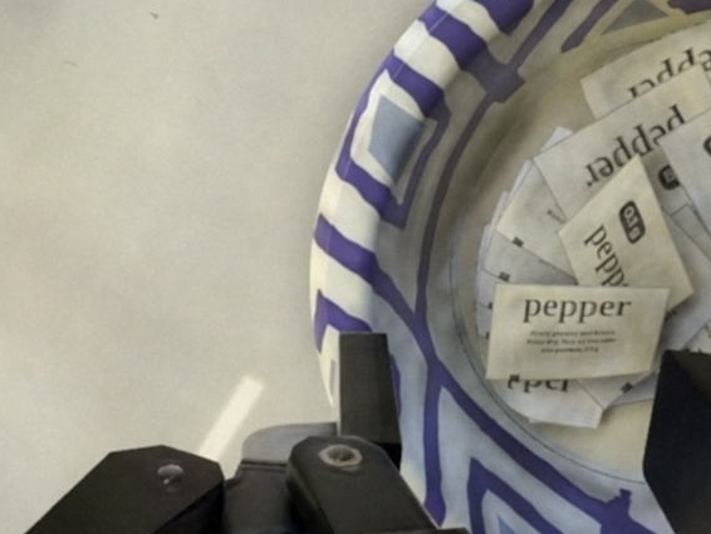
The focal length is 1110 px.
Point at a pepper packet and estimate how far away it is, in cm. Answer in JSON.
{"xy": [587, 334], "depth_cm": 23.0}
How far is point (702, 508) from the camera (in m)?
0.146
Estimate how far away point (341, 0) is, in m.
0.233
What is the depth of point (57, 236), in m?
0.248
